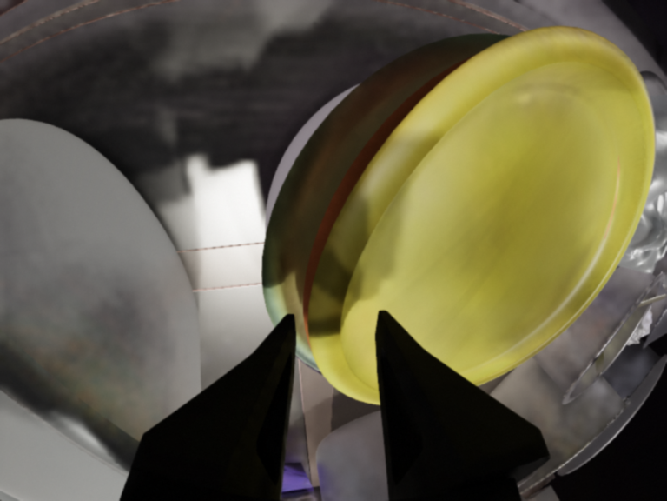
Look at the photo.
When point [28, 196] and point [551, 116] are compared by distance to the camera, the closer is point [28, 196].
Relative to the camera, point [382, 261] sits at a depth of 4.8 inches.
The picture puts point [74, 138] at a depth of 5.4 inches.
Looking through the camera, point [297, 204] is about 4.6 inches away.
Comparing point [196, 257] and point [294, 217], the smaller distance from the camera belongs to point [294, 217].
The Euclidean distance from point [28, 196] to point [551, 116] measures 9.1 inches.
